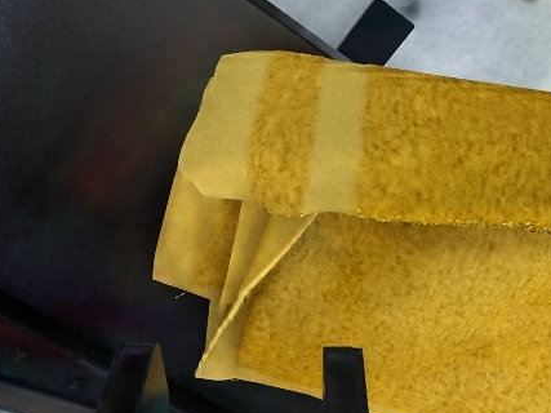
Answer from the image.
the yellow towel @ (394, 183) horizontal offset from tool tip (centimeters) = right 4
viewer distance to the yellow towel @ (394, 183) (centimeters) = 16
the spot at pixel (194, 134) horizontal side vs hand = left
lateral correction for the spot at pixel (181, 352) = left
